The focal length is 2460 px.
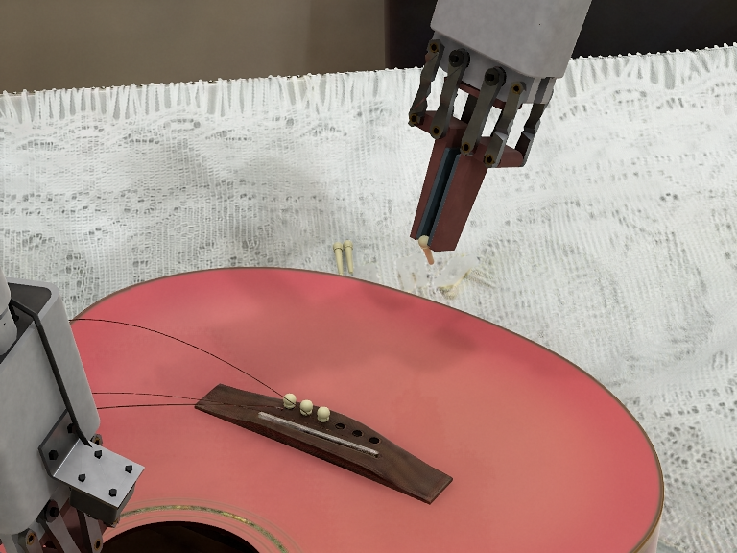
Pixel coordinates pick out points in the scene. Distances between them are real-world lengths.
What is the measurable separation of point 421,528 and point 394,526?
1.5 centimetres

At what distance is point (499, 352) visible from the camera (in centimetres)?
149.3

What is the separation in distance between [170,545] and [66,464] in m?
0.370

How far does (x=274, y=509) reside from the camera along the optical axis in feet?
4.412

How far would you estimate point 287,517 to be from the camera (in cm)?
133.9

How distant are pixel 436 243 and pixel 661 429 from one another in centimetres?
24.1

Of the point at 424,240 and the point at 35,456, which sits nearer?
the point at 35,456

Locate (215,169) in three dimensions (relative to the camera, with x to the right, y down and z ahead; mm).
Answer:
(-114, -79, 1822)

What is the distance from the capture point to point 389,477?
4.492ft

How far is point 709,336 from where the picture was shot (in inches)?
65.85

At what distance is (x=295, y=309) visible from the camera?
4.973 feet

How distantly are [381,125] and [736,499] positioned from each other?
0.449 m

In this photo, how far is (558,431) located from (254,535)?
208mm

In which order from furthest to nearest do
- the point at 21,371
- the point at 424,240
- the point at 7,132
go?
1. the point at 7,132
2. the point at 424,240
3. the point at 21,371

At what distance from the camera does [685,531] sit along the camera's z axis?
1.543 m

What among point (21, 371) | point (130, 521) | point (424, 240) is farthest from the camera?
point (424, 240)

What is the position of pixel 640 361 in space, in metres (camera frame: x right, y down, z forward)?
(0.184, 0.057, 1.657)

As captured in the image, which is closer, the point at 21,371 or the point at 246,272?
the point at 21,371

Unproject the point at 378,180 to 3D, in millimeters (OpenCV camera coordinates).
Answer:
(7, -70, 1806)

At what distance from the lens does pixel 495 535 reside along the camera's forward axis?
1.343 meters

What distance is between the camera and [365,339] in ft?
4.897

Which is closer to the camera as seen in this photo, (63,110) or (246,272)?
(246,272)

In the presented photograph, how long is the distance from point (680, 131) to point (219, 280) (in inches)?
17.95
